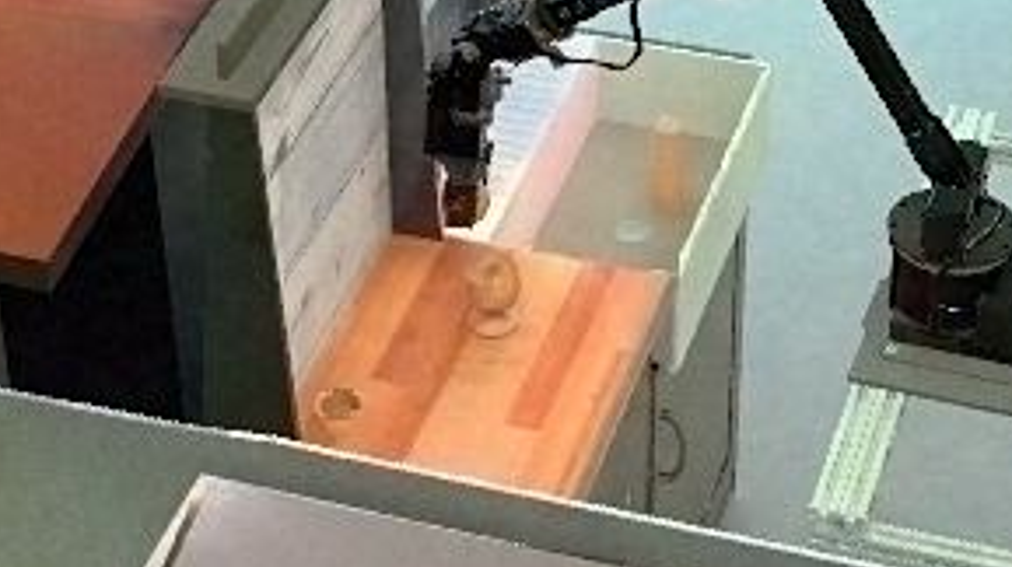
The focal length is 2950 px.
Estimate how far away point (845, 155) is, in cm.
352.1
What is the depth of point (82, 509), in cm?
218.2
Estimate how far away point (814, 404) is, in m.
3.148
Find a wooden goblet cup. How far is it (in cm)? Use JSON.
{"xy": [488, 302], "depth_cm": 238.9}
